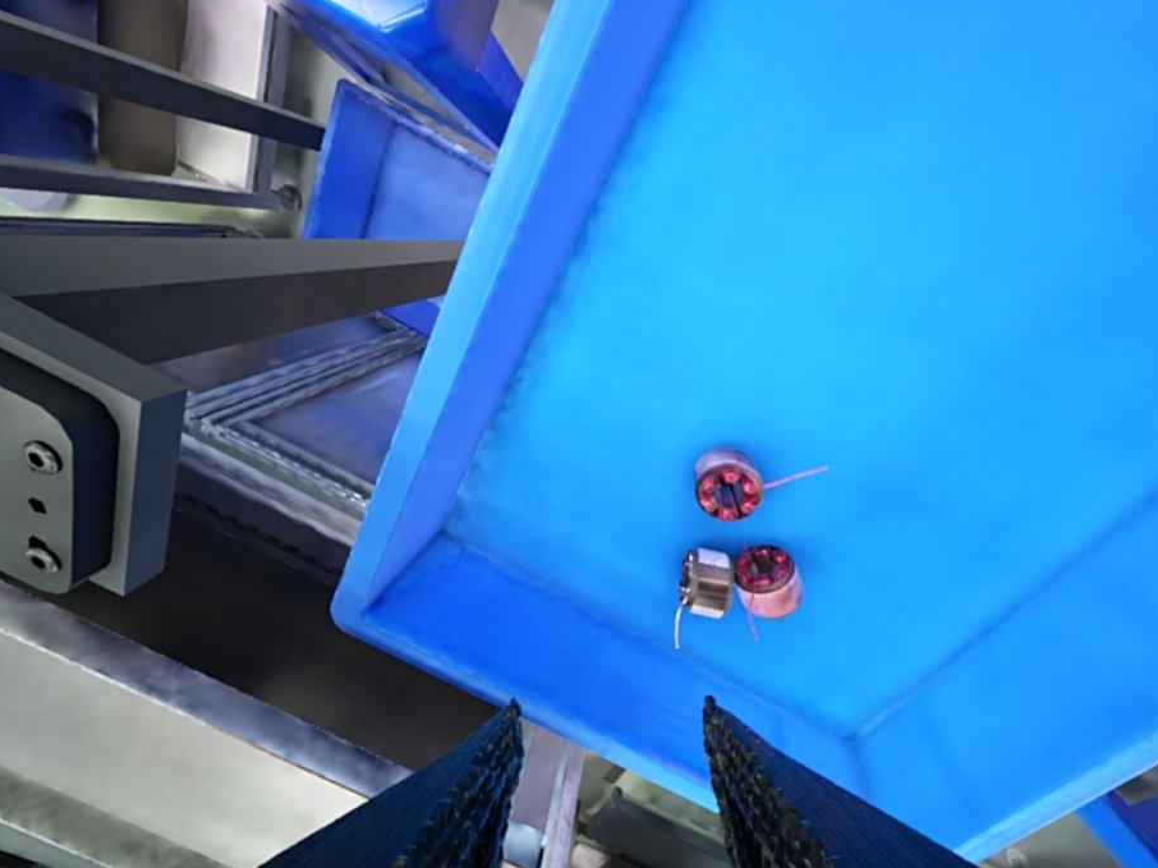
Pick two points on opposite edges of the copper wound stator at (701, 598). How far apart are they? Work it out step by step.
True span ~ 3.0 cm
Edge pixels: (680, 597), (732, 600)
Span in pixels = sqrt((732 - 680)**2 + (600 - 597)**2) = 52 px
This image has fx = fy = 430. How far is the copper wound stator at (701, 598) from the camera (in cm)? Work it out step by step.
Distance from the camera = focal length * true span / span in pixels = 430 * 3.0 / 52 = 24.8 cm
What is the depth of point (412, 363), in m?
0.746
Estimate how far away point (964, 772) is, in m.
0.243
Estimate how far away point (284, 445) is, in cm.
45.8
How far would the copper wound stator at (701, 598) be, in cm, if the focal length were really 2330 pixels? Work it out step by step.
Distance from the camera = focal length * true span / span in pixels = 2330 * 3.0 / 52 = 134.4 cm
